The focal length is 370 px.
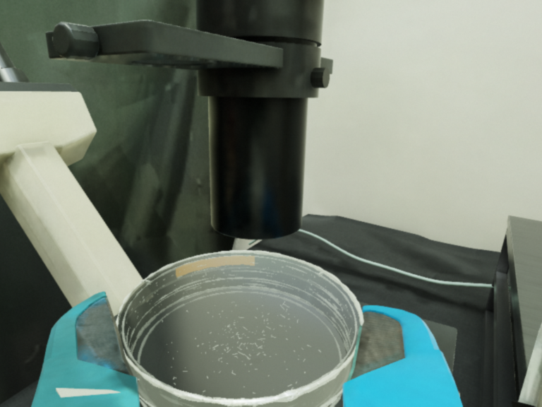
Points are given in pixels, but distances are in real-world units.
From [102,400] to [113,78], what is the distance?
1125 mm

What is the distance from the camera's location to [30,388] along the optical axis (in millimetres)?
400

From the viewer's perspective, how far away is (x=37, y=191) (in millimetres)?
256

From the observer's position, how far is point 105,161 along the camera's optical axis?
3.605 feet

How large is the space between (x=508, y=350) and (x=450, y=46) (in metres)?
0.646

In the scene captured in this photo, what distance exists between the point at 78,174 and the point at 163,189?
0.797 feet

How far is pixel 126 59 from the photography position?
0.332 ft

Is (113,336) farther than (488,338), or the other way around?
(488,338)

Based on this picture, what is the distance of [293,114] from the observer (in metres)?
0.155

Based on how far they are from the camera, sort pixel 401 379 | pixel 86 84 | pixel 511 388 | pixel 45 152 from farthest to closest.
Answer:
pixel 86 84 > pixel 511 388 > pixel 45 152 > pixel 401 379

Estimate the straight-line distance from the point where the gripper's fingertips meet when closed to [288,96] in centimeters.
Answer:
9.9

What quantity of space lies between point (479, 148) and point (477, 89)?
0.407ft

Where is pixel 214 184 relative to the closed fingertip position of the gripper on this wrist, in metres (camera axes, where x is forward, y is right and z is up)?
(0.003, -0.013, 0.061)

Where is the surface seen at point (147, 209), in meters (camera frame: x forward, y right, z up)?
(1.165, -0.396, -0.019)

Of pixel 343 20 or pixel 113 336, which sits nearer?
pixel 113 336

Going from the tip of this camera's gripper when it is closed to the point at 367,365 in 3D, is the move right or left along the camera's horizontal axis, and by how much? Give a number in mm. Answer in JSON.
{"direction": "right", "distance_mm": 41}

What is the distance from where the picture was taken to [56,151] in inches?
10.99

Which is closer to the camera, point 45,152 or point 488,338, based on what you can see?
point 45,152

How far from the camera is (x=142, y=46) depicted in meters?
0.084

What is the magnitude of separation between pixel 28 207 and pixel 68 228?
3.6 centimetres

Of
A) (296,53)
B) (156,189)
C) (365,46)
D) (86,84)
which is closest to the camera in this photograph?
(296,53)

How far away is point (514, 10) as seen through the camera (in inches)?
28.87

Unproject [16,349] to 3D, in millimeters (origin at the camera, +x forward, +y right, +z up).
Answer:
(1046, -745, -426)

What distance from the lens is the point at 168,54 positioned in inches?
3.51

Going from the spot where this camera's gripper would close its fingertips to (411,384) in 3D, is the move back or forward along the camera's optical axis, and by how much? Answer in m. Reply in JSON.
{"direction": "back", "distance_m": 0.069}

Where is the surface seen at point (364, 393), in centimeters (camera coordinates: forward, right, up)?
(9.3, 2.3, -4.7)

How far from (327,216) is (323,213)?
19mm
